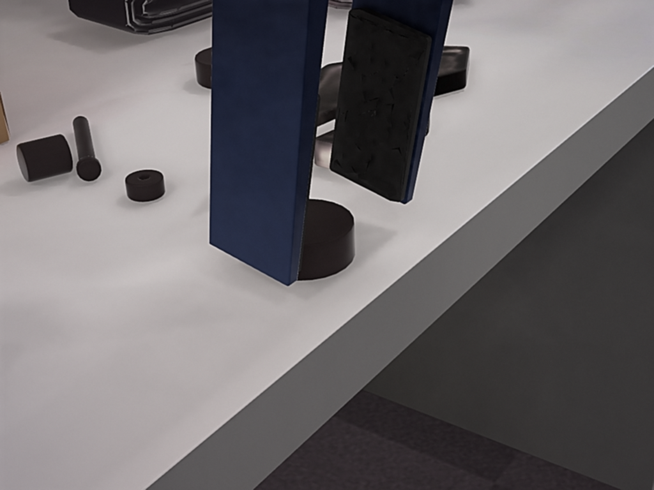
Q: distance camera the short black cylinder located at <149, 189>
Tell me briefly.
A: Roughly 32.5 centimetres.
Q: Kindly provide the distance between the long black bolt located at <83, 140> and the short black cylinder located at <149, 189>. Tell me briefly.
A: About 4.5 centimetres, straight-line.
Q: Tell me: the point at <564, 408> or the long black bolt located at <83, 140>, which is nearer the camera? Reply in plain English.
A: The long black bolt located at <83, 140>, by the look of it.
Q: Quick one: depth of the point at <610, 395>? Answer in a sentence.
A: The point at <610, 395> sits about 117.9 centimetres away.
